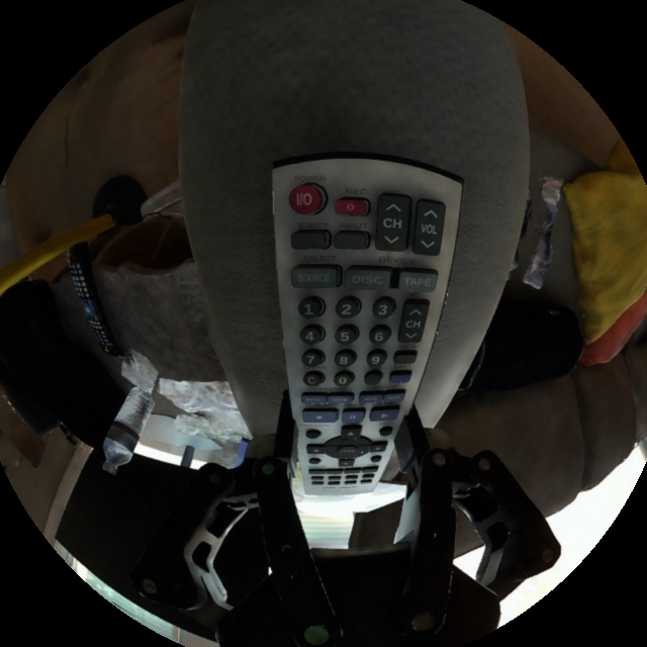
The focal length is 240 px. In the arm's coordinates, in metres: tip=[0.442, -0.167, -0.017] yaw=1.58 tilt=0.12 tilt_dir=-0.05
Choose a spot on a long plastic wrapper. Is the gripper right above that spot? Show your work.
Long plastic wrapper: at (544, 220)
Spot straight below the gripper: (343, 368)
Gap right in the image ~ 0.354 m
Gap up in the image ~ 0.090 m
Image right, in the arm's axes = (cos(yaw), sin(yaw)) = (cos(1.58), sin(1.58)) = (-0.009, 1.000)
Image up, in the arm's axes = (-sin(yaw), cos(yaw)) = (-1.000, -0.009)
Move = gap right * image right + gap up * image up = 0.354 * (-0.009, 1.000) + 0.090 * (-1.000, -0.009) = (-0.093, 0.353) m
New position = tip + move = (0.442, -0.167) + (-0.093, 0.353) = (0.349, 0.186) m
Length of the move = sqrt((-0.093)**2 + 0.353**2) = 0.365 m
Lined up (within 0.02 m)? 0.365 >= 0.02, so no
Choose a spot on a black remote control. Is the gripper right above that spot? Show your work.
Black remote control: at (86, 289)
Spot straight below the gripper: (343, 368)
Gap right in the image ~ -0.360 m
Gap up in the image ~ 0.004 m
Image right, in the arm's axes = (cos(yaw), sin(yaw)) = (cos(1.58), sin(1.58)) = (-0.009, 1.000)
Image up, in the arm's axes = (-sin(yaw), cos(yaw)) = (-1.000, -0.009)
Move = gap right * image right + gap up * image up = -0.360 * (-0.009, 1.000) + 0.004 * (-1.000, -0.009) = (-0.001, -0.360) m
New position = tip + move = (0.442, -0.167) + (-0.001, -0.360) = (0.441, -0.527) m
Length of the move = sqrt((-0.001)**2 + (-0.360)**2) = 0.360 m
Lined up (within 0.02 m)? 0.360 >= 0.02, so no
